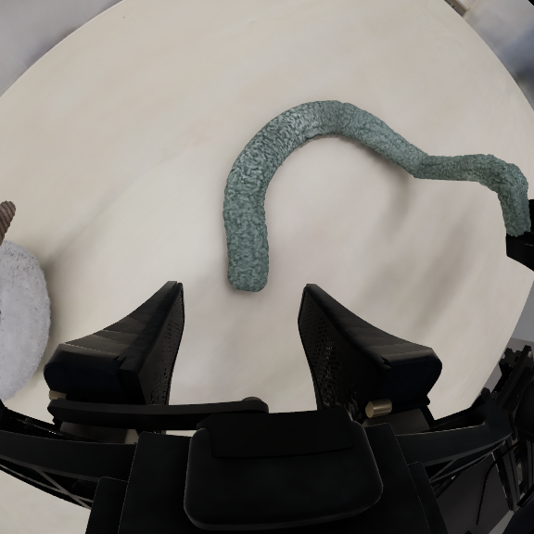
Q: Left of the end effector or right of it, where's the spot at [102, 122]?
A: left
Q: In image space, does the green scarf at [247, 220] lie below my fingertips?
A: no
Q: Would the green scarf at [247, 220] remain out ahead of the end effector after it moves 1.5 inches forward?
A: yes
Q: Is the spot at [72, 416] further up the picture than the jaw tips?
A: no
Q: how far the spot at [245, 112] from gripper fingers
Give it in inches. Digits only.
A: 7.2
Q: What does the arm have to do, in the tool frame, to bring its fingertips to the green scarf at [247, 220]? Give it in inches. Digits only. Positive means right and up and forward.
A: [0.3, 0.4, 3.5]
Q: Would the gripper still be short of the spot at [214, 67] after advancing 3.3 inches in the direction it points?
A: yes
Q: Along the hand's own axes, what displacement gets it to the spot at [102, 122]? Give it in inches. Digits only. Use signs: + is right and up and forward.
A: [-4.9, 3.8, 5.7]
